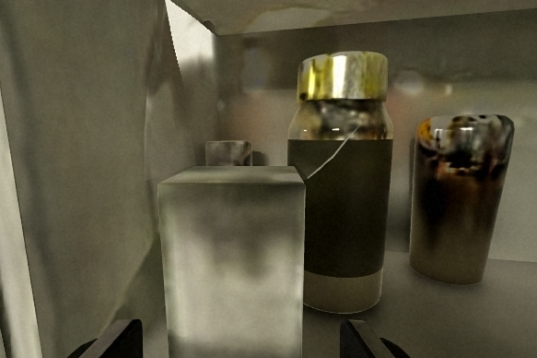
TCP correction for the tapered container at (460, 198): 17.3 centimeters to the right / 3.8 centimeters up
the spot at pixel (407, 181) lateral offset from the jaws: 17.0 centimeters to the right
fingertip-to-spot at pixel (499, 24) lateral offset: 23.2 centimeters to the right
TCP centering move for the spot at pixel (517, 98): 25.4 centimeters to the right / 13.0 centimeters up
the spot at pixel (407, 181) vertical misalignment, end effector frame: 5.2 centimeters up
